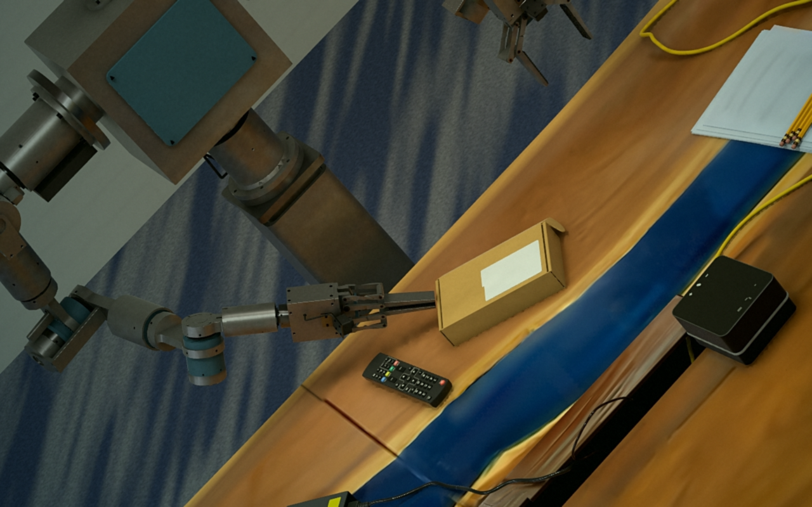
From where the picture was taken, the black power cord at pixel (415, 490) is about 4.28 meters away.
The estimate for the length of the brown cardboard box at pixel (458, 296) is 0.22 meters.
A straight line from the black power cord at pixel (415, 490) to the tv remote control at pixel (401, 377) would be 0.24 meters long.
